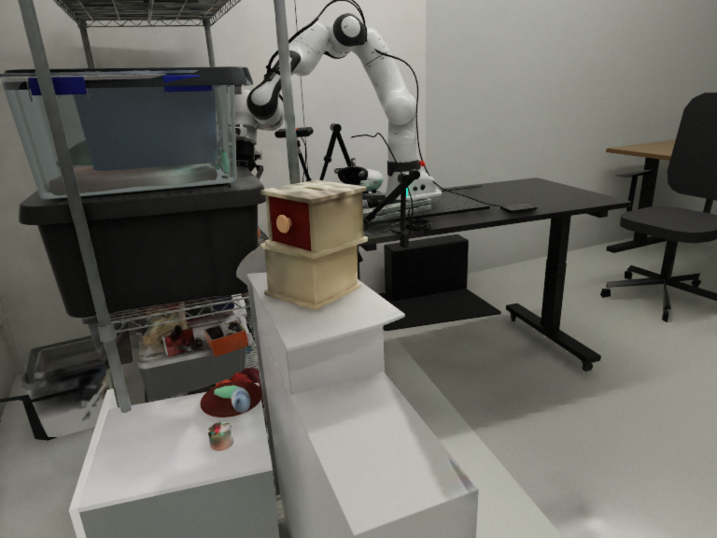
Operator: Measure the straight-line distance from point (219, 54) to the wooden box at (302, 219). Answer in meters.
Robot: About 1.77 m
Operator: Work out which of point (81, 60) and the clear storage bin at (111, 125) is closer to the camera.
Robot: The clear storage bin at (111, 125)
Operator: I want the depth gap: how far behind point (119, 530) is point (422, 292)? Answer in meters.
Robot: About 2.04 m
